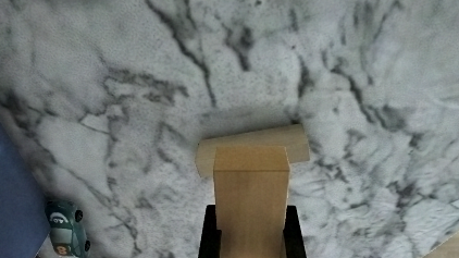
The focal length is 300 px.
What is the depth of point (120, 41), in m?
0.178
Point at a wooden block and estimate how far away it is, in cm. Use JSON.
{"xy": [238, 188], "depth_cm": 10.0}
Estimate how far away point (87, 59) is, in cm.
18.4
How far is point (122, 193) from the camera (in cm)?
24.7
